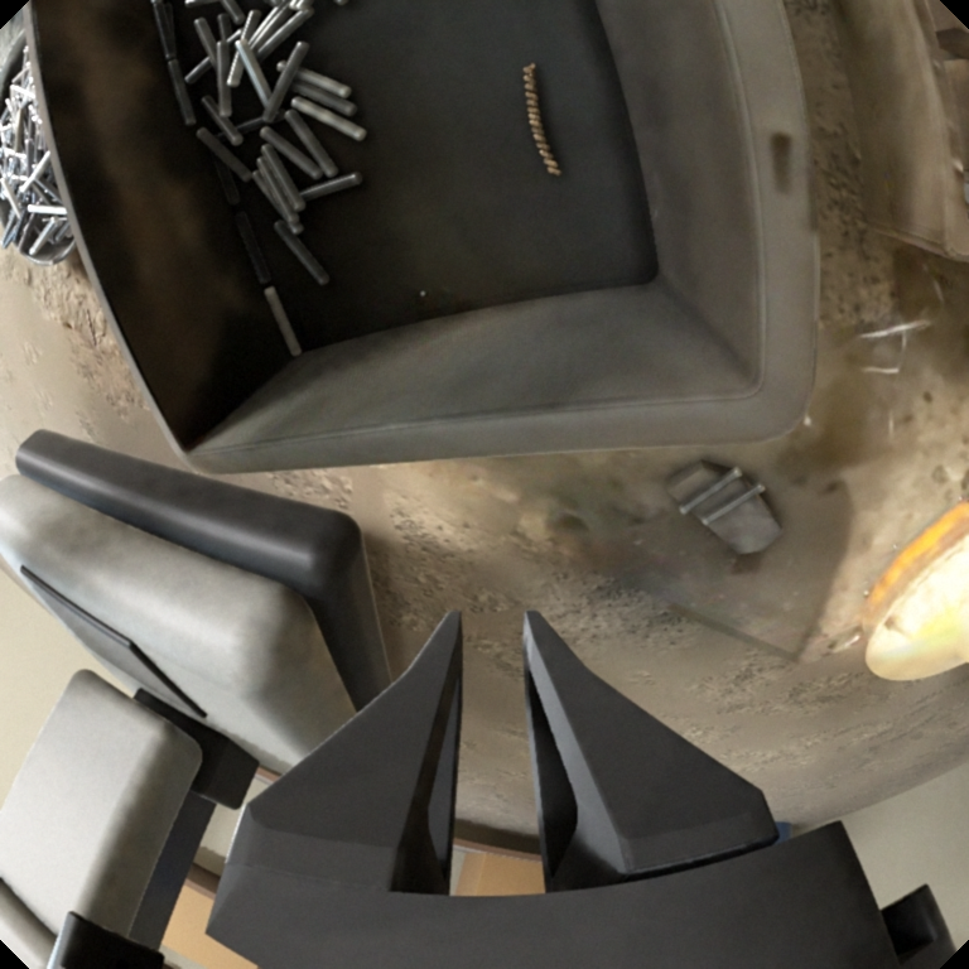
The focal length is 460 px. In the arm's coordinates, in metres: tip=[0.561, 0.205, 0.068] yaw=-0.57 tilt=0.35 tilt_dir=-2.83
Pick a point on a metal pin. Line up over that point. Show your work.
Metal pin: at (319, 114)
Going straight down, the gripper lands at: (535, 445)
Error right in the image ~ -0.140 m
Error up in the image ~ 0.137 m
Image right, in the arm's axes = (cos(yaw), sin(yaw)) = (cos(-0.57), sin(-0.57)) = (0.842, -0.540)
Image up, in the arm's axes = (-sin(yaw), cos(yaw)) = (0.540, 0.842)
Move = error right * image right + error up * image up = -0.140 * (0.842, -0.540) + 0.137 * (0.540, 0.842) = (-0.044, 0.191) m
Goal = tip + move = (0.561, 0.205) + (-0.044, 0.191) = (0.517, 0.396) m
Length of the move = sqrt((-0.044)**2 + 0.191**2) = 0.196 m
Already lined up (within 0.02 m)? 0.196 >= 0.02, so no
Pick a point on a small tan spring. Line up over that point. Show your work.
Small tan spring: at (535, 112)
Going straight down, the gripper lands at: (535, 445)
Error right in the image ~ -0.019 m
Error up in the image ~ 0.127 m
Image right, in the arm's axes = (cos(yaw), sin(yaw)) = (cos(-0.57), sin(-0.57)) = (0.842, -0.540)
Image up, in the arm's axes = (-sin(yaw), cos(yaw)) = (0.540, 0.842)
Move = error right * image right + error up * image up = -0.019 * (0.842, -0.540) + 0.127 * (0.540, 0.842) = (0.053, 0.117) m
Goal = tip + move = (0.561, 0.205) + (0.053, 0.117) = (0.614, 0.322) m
Length of the move = sqrt(0.053**2 + 0.117**2) = 0.128 m
Already lined up (within 0.02 m)? 0.128 >= 0.02, so no
